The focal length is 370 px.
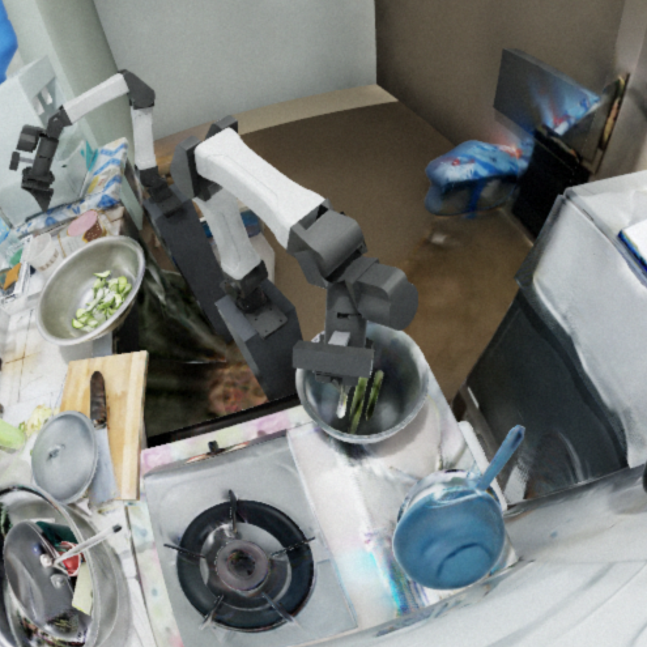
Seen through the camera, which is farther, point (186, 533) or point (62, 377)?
point (62, 377)

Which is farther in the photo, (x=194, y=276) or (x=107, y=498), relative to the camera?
(x=194, y=276)

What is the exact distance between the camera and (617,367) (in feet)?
1.67

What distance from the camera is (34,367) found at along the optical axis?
86.2 centimetres

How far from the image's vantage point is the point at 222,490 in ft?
1.76

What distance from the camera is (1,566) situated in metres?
0.47

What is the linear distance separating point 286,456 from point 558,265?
594mm

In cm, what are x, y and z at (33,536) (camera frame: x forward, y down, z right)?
(45.1, 40.3, -52.7)

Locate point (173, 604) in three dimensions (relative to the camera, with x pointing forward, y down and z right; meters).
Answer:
(0.431, 0.447, -0.230)

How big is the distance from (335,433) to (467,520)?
242 mm

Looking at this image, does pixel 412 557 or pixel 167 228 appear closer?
pixel 412 557

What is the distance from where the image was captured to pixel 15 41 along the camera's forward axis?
60.7 cm

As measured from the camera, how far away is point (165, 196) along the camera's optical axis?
1070 mm

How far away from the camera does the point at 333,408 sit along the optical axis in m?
0.69

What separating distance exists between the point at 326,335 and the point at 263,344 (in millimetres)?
389

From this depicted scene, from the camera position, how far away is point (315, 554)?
47.7cm

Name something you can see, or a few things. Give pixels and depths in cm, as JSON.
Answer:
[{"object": "grey gas stove", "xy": [275, 472], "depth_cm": 55.0}, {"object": "steel bowl", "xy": [111, 248], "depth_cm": 89.1}, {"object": "wooden cutting board", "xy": [124, 438], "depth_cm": 66.6}, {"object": "blue utensil", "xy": [442, 524], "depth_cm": 45.7}, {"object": "large round metal container", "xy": [9, 506], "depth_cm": 51.2}]

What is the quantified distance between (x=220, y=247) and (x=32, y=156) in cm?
85.8
